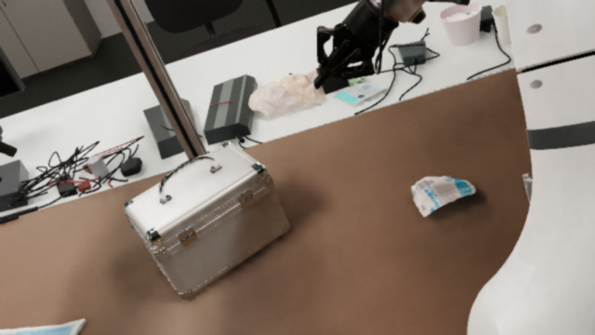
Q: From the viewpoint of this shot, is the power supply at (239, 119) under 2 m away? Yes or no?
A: yes
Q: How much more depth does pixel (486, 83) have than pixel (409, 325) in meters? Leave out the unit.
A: 0.480
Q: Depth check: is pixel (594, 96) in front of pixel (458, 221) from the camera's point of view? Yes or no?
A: yes
